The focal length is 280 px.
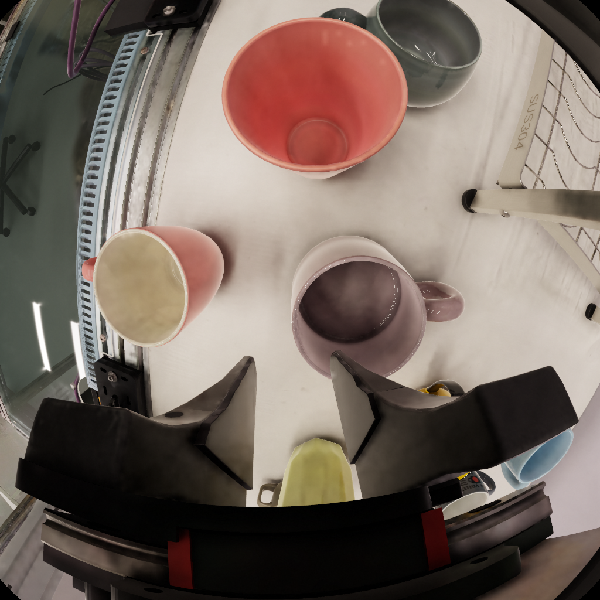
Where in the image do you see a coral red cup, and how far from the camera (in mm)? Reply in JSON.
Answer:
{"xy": [333, 98], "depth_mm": 172}

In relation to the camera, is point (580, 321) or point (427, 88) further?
point (580, 321)

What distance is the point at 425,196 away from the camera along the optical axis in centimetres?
23.2

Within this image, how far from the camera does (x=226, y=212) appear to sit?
9.81 inches

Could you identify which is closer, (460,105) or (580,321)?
(460,105)

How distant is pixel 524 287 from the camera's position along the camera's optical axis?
0.248 m

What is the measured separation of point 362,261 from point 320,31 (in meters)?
0.186

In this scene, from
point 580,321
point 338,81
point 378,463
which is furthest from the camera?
point 580,321

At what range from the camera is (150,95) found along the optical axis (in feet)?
0.733

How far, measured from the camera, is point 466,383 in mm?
286

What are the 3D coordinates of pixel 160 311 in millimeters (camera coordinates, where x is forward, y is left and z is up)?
(225, 122, -10)

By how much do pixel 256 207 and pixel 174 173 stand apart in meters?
0.093

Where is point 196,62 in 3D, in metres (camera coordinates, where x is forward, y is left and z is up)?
(0.203, 0.105, 0.242)

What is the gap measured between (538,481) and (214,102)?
2.748 ft

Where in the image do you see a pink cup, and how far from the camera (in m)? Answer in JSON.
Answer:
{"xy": [159, 269], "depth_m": 0.247}

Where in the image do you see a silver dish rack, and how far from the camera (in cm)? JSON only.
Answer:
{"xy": [560, 209], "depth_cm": 10.9}

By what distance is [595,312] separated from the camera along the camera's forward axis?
0.231 metres

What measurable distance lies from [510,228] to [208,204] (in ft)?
1.007

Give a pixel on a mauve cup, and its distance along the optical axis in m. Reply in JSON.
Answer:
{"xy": [334, 296], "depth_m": 0.257}

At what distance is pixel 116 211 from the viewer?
0.258 meters

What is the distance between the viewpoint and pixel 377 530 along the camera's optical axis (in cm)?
2.3
